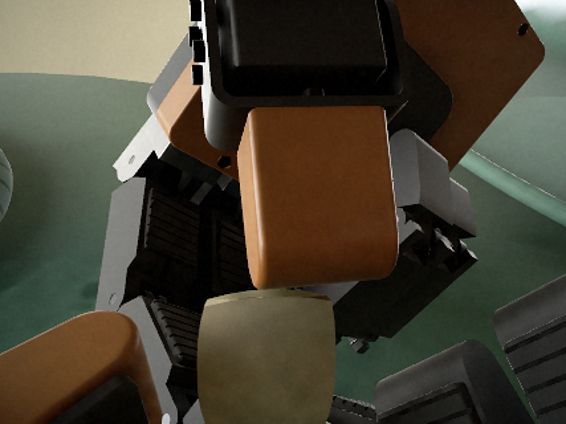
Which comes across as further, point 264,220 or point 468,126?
point 468,126

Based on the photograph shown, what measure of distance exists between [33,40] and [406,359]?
1.782 meters

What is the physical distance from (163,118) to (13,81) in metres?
0.399

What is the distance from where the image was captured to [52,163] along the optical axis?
14.86 inches

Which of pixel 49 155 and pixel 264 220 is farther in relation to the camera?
pixel 49 155

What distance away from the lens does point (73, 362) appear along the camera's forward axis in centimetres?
8.4

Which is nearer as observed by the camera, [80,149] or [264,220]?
[264,220]

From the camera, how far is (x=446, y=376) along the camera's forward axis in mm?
94

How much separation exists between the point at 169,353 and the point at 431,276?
0.109m

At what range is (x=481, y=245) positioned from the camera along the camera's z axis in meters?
0.324

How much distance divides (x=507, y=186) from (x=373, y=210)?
12.84 inches

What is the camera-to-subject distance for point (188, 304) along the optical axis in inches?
7.44

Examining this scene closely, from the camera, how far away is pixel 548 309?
0.085 metres

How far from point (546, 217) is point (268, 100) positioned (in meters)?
0.328

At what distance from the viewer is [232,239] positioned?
0.655ft

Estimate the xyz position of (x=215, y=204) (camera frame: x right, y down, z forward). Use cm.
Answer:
(-2.8, -0.3, 21.7)

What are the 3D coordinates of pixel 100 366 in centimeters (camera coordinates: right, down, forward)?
(-2.8, 2.4, 8.3)

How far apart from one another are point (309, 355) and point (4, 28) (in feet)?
6.074

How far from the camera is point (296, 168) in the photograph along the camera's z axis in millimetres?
86

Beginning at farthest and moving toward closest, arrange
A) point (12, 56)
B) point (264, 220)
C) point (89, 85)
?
point (12, 56), point (89, 85), point (264, 220)

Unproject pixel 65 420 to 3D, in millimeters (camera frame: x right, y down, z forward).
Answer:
(-31, 30, 76)

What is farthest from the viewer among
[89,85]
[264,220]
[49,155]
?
[89,85]

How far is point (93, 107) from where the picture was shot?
463mm
